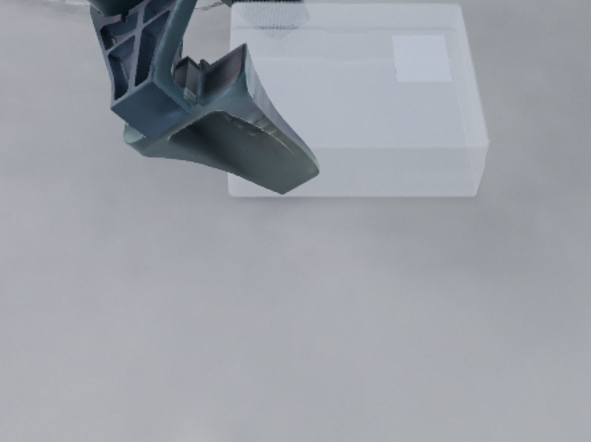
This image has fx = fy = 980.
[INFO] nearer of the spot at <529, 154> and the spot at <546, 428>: The spot at <546, 428>.
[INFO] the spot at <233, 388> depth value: 37.1cm.
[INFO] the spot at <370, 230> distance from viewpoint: 41.8cm.
